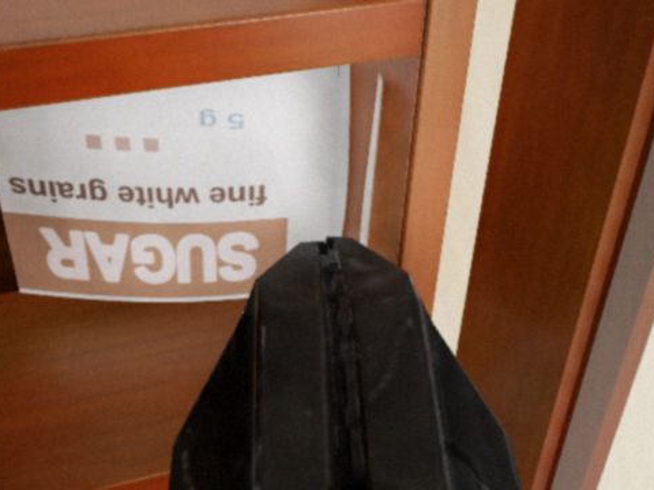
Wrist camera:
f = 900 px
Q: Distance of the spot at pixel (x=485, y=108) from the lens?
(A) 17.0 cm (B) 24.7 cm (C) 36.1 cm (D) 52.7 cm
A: (A) 17.0 cm
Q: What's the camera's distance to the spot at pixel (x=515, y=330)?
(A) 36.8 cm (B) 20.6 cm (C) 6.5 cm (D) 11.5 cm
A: (D) 11.5 cm
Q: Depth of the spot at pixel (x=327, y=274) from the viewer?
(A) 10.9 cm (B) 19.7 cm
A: (A) 10.9 cm
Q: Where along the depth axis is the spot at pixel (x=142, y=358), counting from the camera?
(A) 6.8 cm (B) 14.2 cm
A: (B) 14.2 cm
